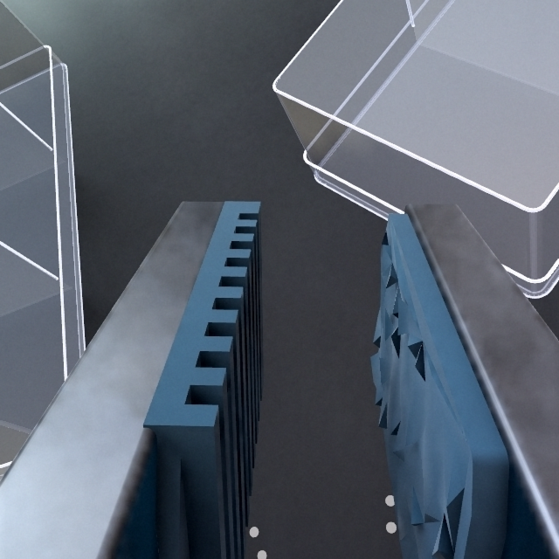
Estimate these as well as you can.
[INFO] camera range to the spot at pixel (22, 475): 33 mm.
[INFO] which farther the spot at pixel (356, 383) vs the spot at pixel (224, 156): The spot at pixel (224, 156).
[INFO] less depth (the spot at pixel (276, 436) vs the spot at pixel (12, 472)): The spot at pixel (12, 472).
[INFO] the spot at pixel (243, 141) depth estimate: 279 mm.
